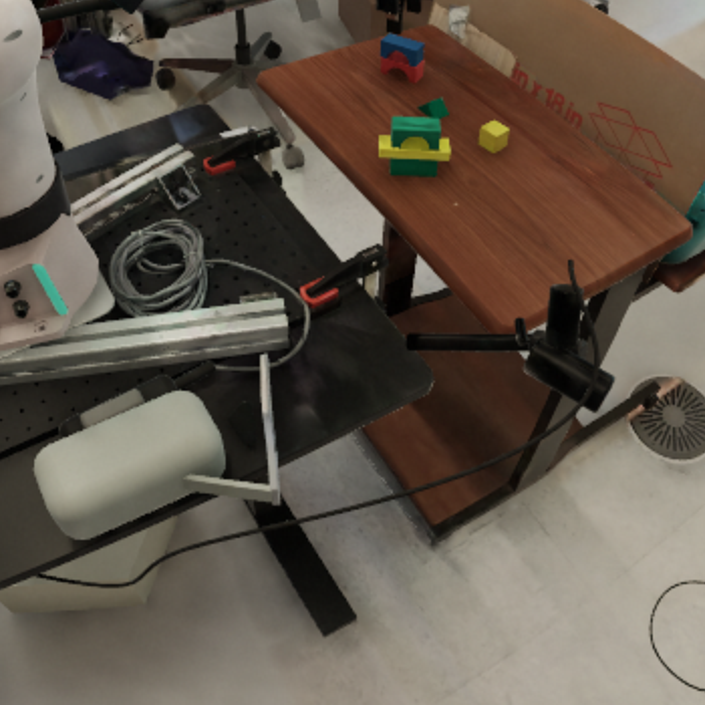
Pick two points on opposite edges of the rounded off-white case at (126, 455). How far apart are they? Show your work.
Physical span: about 21.8 cm
Edges: (34, 472), (273, 429)
Span in the image = sqrt((273 - 34)^2 + (472 - 429)^2) = 243 px
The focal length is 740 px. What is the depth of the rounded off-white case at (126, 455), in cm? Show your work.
Distance = focal length * physical span / span in the image = 740 * 21.8 / 243 = 66.4 cm
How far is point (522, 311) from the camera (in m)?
0.778
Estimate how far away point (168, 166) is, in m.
0.933
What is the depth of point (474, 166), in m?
0.949
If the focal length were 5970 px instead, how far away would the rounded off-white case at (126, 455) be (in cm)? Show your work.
Distance = focal length * physical span / span in the image = 5970 * 21.8 / 243 = 535.6 cm
